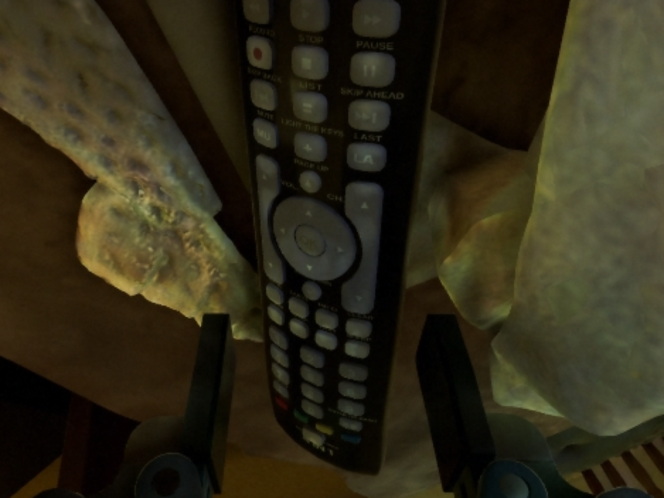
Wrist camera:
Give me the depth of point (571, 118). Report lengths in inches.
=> 3.6
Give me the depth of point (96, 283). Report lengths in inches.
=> 6.8
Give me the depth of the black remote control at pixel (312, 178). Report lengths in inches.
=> 4.8
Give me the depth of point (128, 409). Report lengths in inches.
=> 9.2
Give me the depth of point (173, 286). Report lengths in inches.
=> 6.3
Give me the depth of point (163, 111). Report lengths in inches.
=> 5.1
